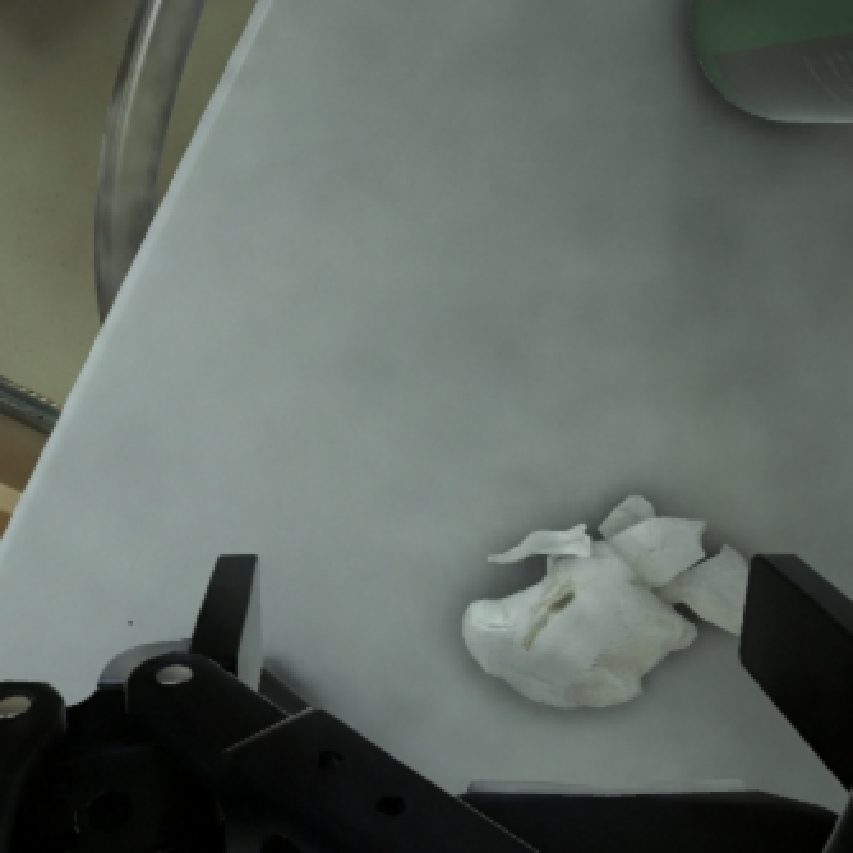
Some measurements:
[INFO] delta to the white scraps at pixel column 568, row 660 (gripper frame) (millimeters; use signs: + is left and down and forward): (-47, 80, 106)
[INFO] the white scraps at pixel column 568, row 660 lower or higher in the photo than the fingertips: lower
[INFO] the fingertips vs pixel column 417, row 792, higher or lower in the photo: higher
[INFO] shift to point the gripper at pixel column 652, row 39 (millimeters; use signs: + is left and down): (-62, -111)
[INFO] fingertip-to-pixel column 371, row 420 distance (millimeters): 127
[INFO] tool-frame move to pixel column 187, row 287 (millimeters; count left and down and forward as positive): (75, -40, 123)
